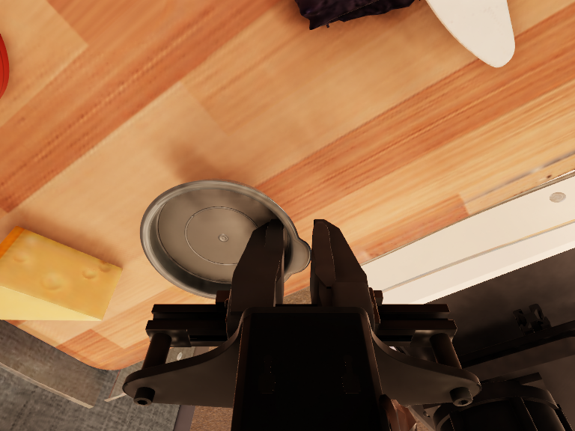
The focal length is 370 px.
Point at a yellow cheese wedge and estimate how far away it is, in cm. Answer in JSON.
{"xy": [73, 274], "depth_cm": 19.9}
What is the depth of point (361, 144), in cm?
16.9
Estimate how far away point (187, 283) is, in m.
0.167
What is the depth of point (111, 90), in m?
0.154
